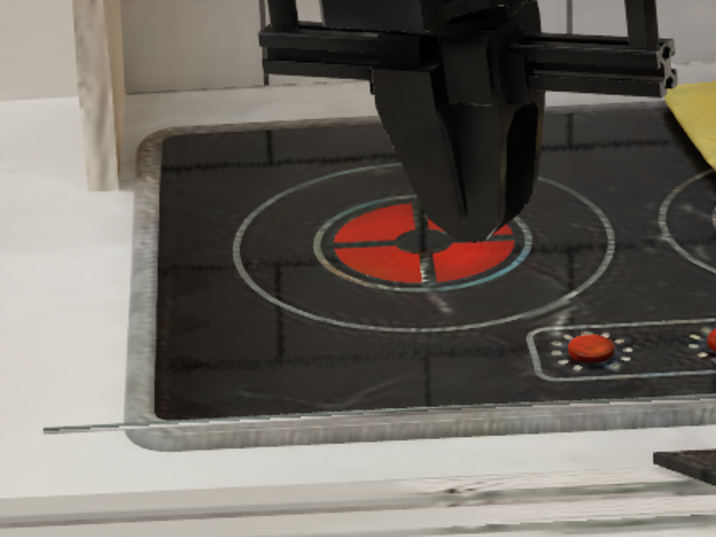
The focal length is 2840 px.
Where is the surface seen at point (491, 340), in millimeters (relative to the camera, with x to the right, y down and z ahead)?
(35, 19, 752)

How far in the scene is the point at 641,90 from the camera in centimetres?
60.7

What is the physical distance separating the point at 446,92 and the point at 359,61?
0.028m

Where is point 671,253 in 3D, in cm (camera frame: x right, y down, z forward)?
(8.7, -0.4, 79.3)

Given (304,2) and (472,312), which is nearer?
(472,312)

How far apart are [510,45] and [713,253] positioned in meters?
0.190

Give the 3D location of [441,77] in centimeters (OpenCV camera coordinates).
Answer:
(1.8, -4.2, 62.2)

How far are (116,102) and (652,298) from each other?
0.186 m

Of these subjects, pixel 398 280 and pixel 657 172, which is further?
pixel 657 172

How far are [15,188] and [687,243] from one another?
20.4 cm

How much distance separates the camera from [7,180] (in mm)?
861

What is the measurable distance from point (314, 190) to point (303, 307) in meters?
0.074

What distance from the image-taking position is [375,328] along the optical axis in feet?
2.491

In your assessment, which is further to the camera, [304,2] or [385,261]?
[304,2]

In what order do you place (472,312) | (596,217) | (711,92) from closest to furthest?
1. (472,312)
2. (596,217)
3. (711,92)

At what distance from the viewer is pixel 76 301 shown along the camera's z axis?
2.585 ft

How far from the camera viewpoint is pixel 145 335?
2.492 ft

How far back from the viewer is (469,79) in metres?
0.618

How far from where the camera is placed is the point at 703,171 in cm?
84.0

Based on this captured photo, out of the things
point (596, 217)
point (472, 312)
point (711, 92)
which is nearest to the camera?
point (472, 312)

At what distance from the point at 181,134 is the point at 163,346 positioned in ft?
0.453

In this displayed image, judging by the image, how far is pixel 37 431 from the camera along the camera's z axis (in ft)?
2.375

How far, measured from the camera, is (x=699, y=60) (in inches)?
36.30
